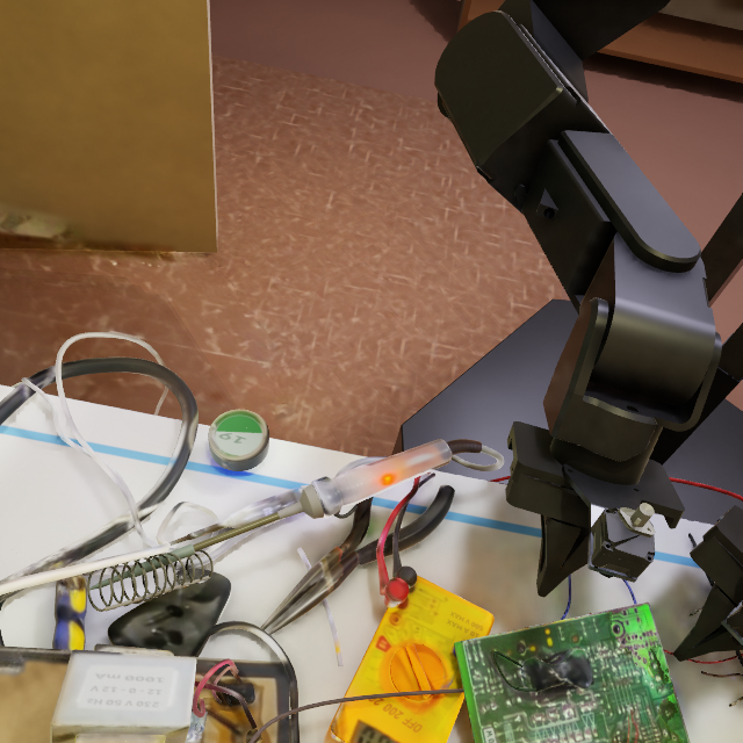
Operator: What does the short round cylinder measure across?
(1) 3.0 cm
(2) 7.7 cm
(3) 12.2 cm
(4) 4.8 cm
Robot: (4)
